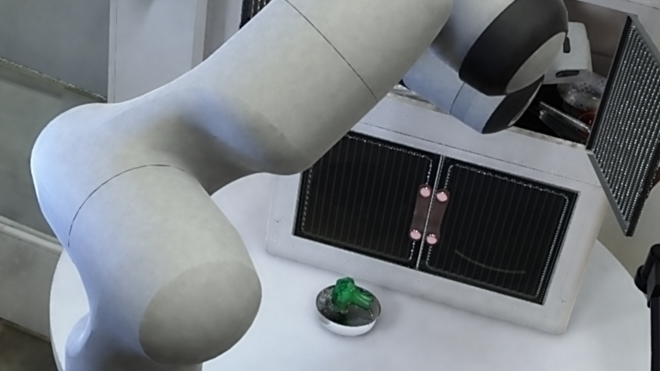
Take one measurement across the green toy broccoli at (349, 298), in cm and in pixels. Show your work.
Real size ~ 5.5 cm
Edge pixels: (334, 287), (364, 310)
Apparent size = sqrt((364 - 334)**2 + (310 - 287)**2) = 38 px
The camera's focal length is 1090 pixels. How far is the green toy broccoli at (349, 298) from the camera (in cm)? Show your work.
Depth = focal length * real size / apparent size = 1090 * 5.5 / 38 = 157.8 cm
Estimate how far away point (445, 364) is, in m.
1.541
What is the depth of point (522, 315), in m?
1.627
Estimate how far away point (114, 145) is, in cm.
79.7
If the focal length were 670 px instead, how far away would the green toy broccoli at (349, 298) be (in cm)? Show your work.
Depth = focal length * real size / apparent size = 670 * 5.5 / 38 = 97.0 cm
